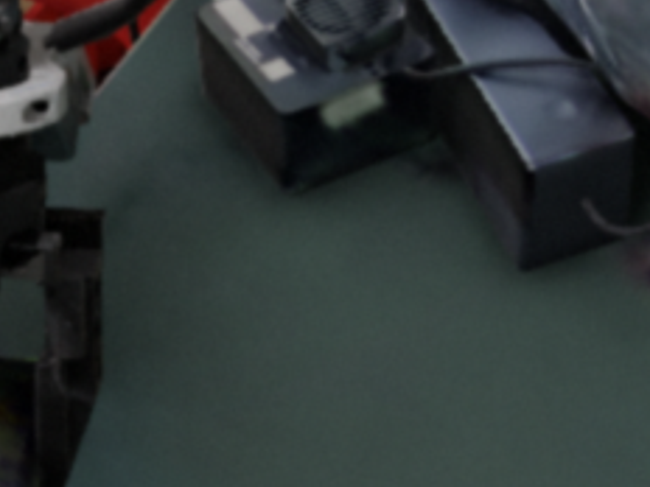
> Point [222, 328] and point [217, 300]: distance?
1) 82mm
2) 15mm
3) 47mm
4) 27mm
2
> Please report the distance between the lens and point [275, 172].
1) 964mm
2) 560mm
1
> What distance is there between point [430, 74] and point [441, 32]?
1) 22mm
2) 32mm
1
